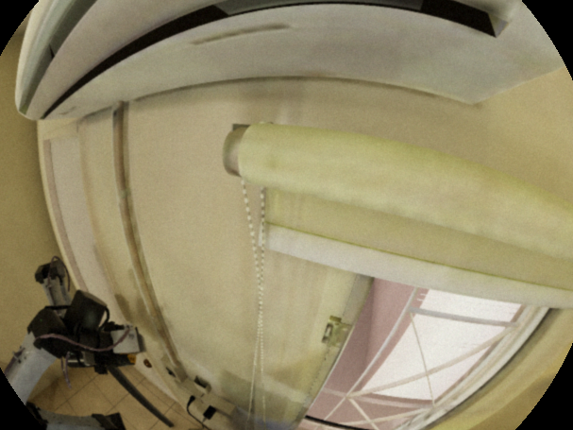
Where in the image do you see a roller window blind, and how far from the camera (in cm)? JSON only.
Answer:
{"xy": [505, 196], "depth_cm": 9.0}

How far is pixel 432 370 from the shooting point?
25.5cm

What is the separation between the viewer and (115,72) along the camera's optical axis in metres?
0.130

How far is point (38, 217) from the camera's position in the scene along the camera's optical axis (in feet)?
2.964

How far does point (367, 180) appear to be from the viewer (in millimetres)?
122

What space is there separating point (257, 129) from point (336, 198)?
7.2 centimetres

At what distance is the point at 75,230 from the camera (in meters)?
0.728

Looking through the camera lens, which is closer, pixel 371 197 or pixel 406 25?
pixel 406 25

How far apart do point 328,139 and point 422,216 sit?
0.078 metres

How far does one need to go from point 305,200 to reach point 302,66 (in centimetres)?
11.6

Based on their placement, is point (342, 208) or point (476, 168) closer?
point (476, 168)

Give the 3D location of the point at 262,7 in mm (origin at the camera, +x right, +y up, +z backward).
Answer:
(-10, 97, -70)

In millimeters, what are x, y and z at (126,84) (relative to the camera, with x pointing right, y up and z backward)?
(-186, 152, -178)

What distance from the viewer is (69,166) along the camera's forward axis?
1.854ft

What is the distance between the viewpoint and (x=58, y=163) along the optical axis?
643mm

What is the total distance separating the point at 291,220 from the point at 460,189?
145mm

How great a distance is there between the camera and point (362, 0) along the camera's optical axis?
56mm

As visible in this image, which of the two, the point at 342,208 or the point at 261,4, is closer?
the point at 261,4

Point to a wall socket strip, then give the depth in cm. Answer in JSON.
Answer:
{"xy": [188, 387], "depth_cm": 57.1}
